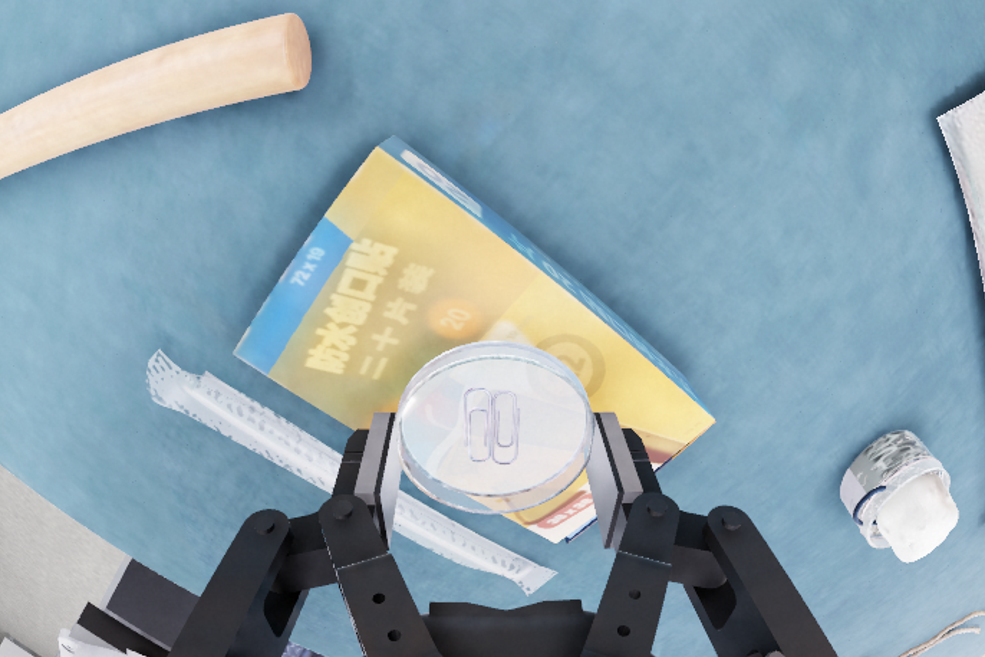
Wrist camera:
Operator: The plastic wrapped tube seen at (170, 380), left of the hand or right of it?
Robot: left
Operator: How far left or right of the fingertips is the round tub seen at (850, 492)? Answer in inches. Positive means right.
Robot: +7.7
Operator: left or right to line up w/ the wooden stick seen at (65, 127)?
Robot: left
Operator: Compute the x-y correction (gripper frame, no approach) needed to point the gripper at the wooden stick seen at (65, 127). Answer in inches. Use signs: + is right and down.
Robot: -5.7, -4.1
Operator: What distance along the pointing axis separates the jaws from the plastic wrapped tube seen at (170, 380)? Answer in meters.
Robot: 0.040
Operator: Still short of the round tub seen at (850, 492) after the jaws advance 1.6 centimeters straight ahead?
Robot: Yes.
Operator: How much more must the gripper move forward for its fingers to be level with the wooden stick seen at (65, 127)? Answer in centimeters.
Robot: 2.7
